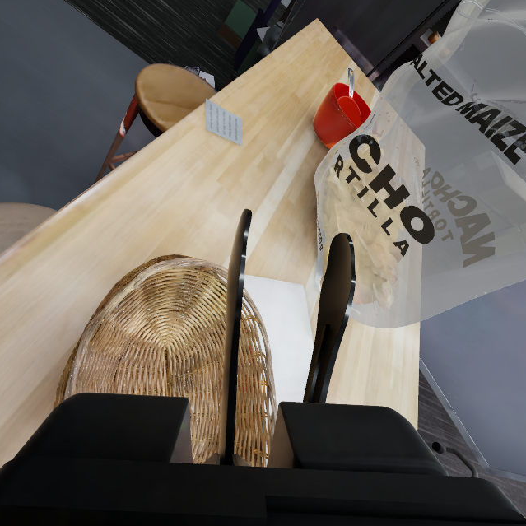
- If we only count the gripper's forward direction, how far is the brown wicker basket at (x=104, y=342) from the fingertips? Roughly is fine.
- 4 inches
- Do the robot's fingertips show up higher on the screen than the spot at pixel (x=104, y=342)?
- no
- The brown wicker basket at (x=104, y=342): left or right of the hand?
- left
